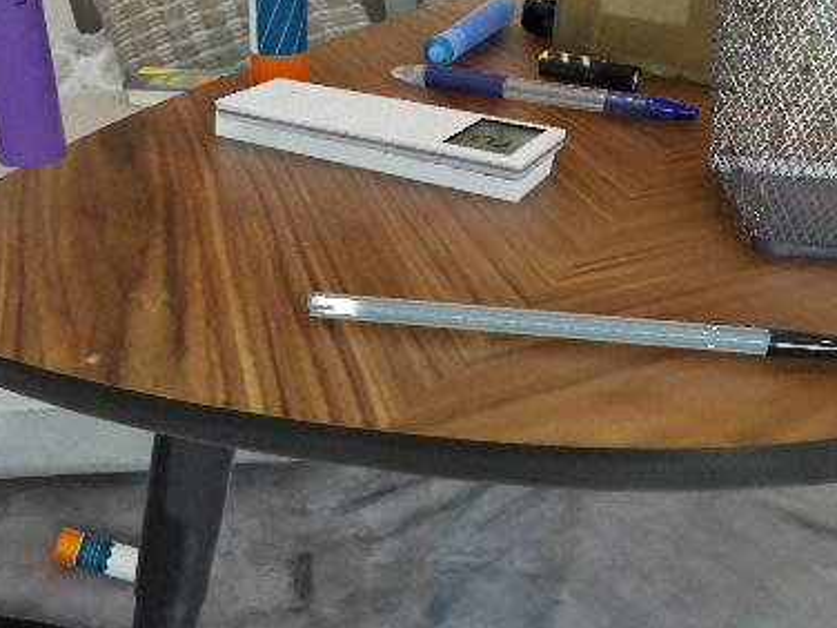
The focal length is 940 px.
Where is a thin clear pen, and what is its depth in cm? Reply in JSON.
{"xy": [615, 328], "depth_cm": 23.5}
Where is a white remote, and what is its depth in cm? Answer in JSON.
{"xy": [270, 101], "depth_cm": 36.8}
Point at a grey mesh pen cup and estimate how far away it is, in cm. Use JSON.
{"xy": [813, 212], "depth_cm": 31.5}
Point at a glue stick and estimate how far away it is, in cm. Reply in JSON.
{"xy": [286, 30], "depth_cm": 42.2}
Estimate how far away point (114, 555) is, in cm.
77.8
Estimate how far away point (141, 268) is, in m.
0.274
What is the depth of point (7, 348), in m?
0.233
